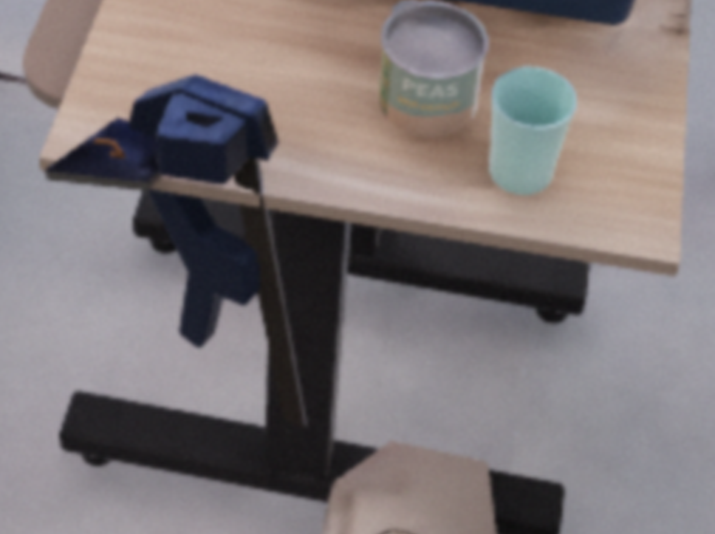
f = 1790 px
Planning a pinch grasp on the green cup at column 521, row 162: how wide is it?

A gripper closing on the green cup at column 521, row 162 needs an opening of about 0.043 m.

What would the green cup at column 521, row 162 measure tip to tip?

Measured end to end, the green cup at column 521, row 162 is approximately 0.077 m.

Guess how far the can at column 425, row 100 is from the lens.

The depth at the can at column 425, row 100 is 1.096 m.

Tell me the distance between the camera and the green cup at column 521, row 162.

The z-distance from the camera to the green cup at column 521, row 162 is 1.063 m.

